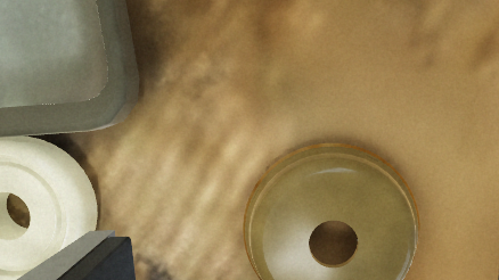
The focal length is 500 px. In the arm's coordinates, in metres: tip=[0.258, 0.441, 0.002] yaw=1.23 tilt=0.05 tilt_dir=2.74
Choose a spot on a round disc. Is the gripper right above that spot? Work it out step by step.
Round disc: at (348, 187)
Going straight down, the gripper lands at: (311, 217)
Offset right in the picture: about 0.008 m
Offset up in the picture: about 0.006 m
Picture right, in the arm's axes = (cos(yaw), sin(yaw)) = (cos(1.23), sin(1.23)) = (0.334, 0.942)
Picture up, in the arm's axes = (-sin(yaw), cos(yaw)) = (-0.942, 0.334)
Move = offset right * picture right + offset up * picture up = 0.008 * (0.334, 0.942) + 0.006 * (-0.942, 0.334) = (-0.003, 0.010) m
Target = tip + move = (0.258, 0.441) + (-0.003, 0.010) = (0.255, 0.451) m
Length of the move = sqrt((-0.003)^2 + 0.010^2) = 0.010 m
Lined up (within 0.02 m)? 0.010 < 0.02, so yes
